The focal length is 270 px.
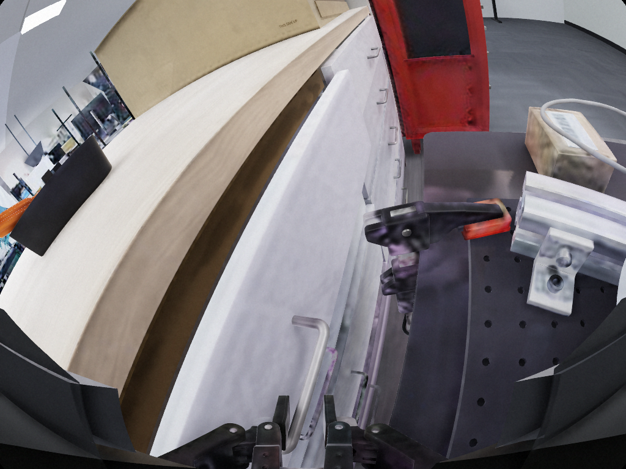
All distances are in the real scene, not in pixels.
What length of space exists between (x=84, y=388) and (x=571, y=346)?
0.693ft

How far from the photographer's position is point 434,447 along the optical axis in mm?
113

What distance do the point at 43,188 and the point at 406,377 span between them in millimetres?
416

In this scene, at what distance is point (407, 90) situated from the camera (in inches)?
42.00

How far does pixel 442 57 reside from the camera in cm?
87.2

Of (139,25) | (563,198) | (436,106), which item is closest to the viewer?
(563,198)

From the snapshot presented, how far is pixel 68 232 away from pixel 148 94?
718 mm

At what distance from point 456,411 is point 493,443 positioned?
1.31 inches

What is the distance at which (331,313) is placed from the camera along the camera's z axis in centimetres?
26.0

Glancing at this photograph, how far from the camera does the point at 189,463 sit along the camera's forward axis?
0.251 ft

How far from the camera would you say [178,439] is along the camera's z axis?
9.1cm

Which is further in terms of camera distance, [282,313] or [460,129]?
[460,129]

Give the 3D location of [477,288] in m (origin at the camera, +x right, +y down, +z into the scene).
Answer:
(0.113, 0.037, 0.158)

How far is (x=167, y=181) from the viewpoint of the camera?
0.148 metres

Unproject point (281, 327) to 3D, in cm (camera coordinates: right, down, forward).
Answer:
(-2.2, 6.5, 17.8)

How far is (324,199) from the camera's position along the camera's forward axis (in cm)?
24.6

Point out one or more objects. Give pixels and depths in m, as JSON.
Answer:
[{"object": "white cable", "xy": [587, 148], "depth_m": 0.135}]

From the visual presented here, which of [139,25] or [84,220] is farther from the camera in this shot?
[139,25]
